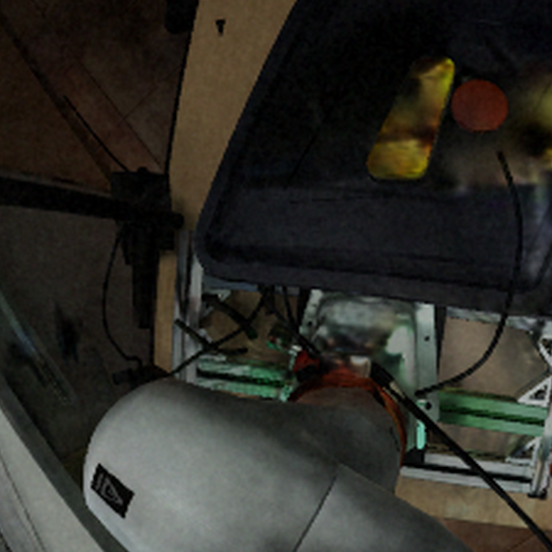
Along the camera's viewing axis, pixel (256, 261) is forty-five centimetres out.
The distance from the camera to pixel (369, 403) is thirty-nine centimetres.
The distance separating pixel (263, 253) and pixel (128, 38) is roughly one hundred forty-three centimetres.
